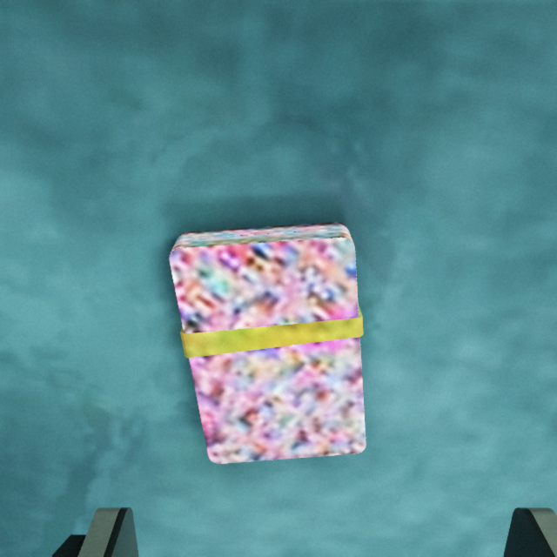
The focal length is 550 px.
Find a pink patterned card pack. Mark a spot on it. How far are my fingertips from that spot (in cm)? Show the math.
Where the fingertips would meet: pixel (320, 514), depth ≈ 13.1 cm
Pink patterned card pack: pixel (243, 315), depth ≈ 17.5 cm
Ahead = object depth - fingertip depth = 17.5 - 13.1 = 4.4 cm
Right of the fingertips ≈ -2.1 cm
Down from the fingertips ≈ -4.5 cm
Total distance = √(ahead² + right² + down²) = √(4.4² + (-2.1)² + (-4.5)²) = 6.6 cm
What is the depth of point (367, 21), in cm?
15.6
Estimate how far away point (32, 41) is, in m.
0.157
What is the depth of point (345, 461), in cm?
21.8
